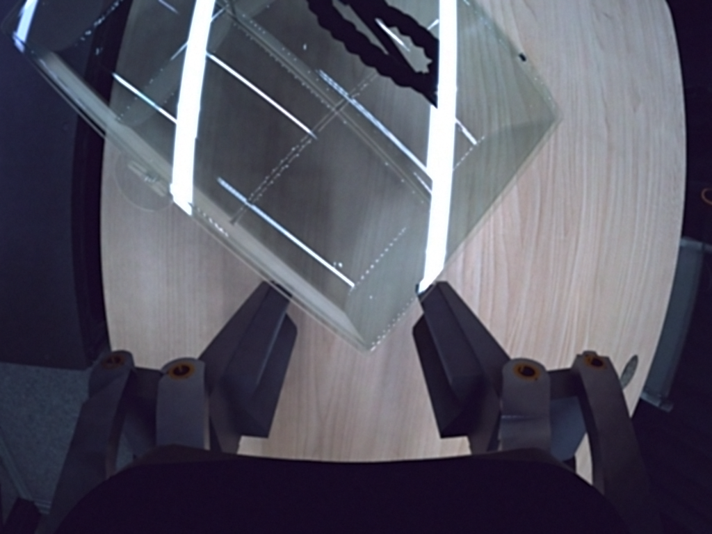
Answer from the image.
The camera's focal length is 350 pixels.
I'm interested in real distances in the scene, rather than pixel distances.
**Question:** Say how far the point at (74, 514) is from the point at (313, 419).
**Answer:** The actual distance between the point at (74, 514) and the point at (313, 419) is close to 203 mm.

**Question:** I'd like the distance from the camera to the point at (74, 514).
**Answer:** The point at (74, 514) is at a depth of 9 mm.

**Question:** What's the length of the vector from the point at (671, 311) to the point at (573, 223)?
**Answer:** The distance separating the point at (671, 311) and the point at (573, 223) is roughly 1625 mm.

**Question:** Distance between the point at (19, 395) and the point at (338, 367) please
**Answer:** The real-world distance between the point at (19, 395) and the point at (338, 367) is approximately 1082 mm.

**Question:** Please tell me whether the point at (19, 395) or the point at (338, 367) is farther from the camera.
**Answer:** Out of the point at (19, 395) and the point at (338, 367), the one further from the camera is the point at (19, 395).

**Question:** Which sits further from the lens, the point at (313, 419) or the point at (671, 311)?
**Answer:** Of the two, the point at (671, 311) and the point at (313, 419), the farther is the point at (671, 311).

